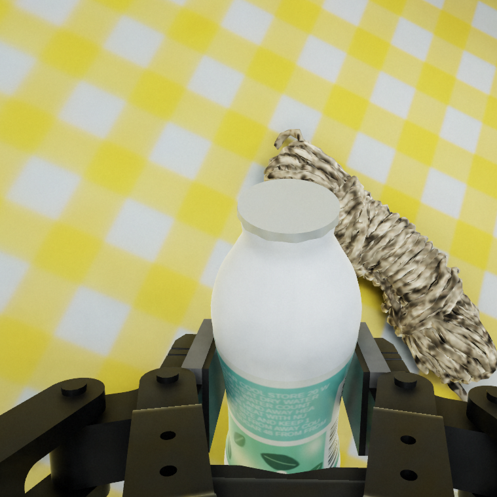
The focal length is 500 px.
whats the distance gripper tips -> the rope coil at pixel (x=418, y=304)

14 centimetres.

